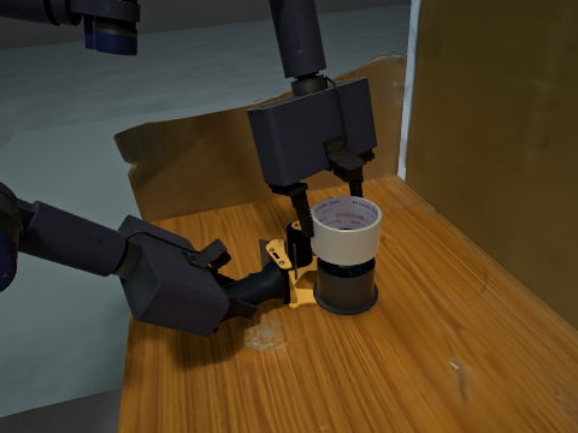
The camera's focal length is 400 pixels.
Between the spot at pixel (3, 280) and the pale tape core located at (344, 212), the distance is 37 cm.
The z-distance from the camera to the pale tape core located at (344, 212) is 52 cm.
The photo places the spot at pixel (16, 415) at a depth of 92 cm.
